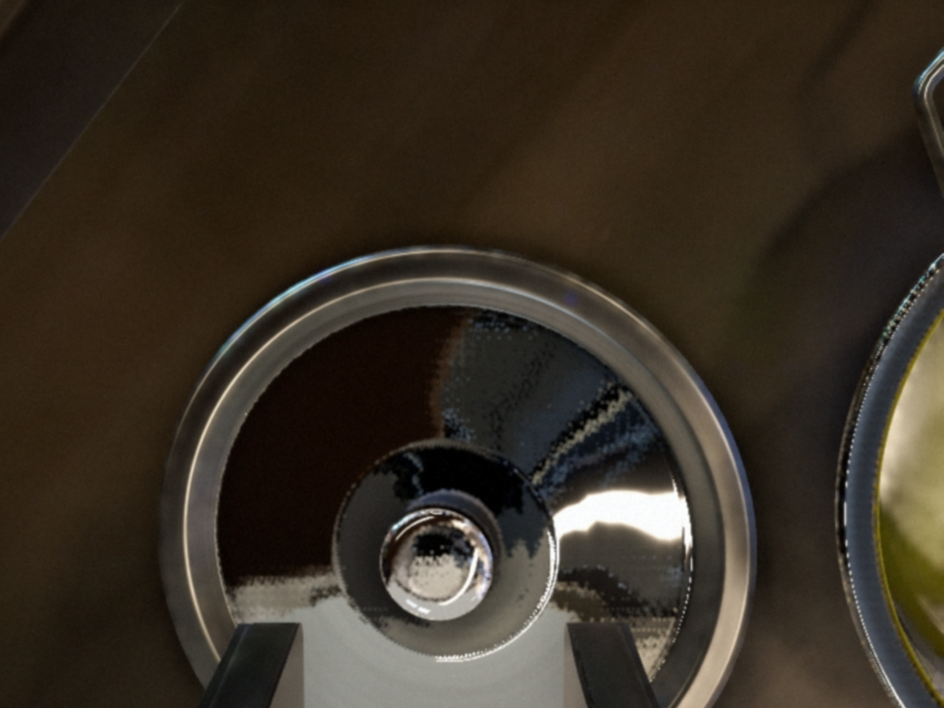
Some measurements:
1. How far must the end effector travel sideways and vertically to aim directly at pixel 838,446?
Pointing the fingers straight at pixel 838,446 calls for a shift of 6.3 centimeters to the right and 2.0 centimeters up.
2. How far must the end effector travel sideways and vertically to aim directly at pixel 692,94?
Pointing the fingers straight at pixel 692,94 calls for a shift of 3.9 centimeters to the right and 7.3 centimeters up.
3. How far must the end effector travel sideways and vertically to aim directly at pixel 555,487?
Pointing the fingers straight at pixel 555,487 calls for a shift of 1.9 centimeters to the right and 1.2 centimeters up.
